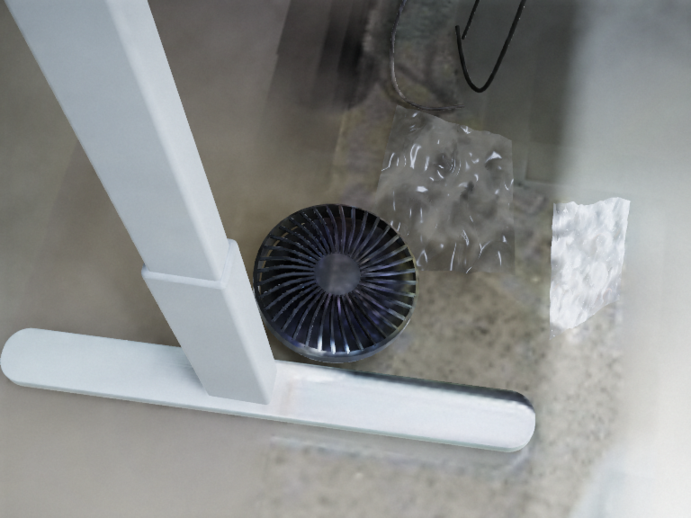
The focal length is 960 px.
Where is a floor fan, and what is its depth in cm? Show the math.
Position in the image: (309, 277)
Edge pixels: (253, 283), (419, 283)
Size in the image = 419 - 253 = 166 px
Real size ~ 20.6 cm
Depth = focal length * real size / size in the image = 960 * 20.6 / 166 = 119.1 cm
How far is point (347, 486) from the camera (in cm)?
115.1
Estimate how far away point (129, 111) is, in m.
0.611
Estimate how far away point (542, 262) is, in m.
1.269
